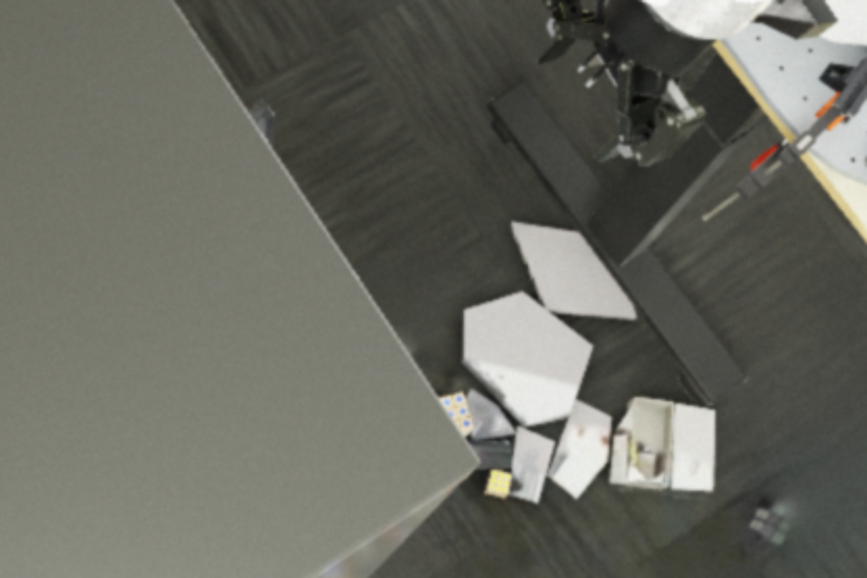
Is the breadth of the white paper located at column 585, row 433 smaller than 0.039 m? No
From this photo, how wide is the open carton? 0.15 m
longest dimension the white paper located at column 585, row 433 0.14 m
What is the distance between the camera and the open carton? 2.37 m
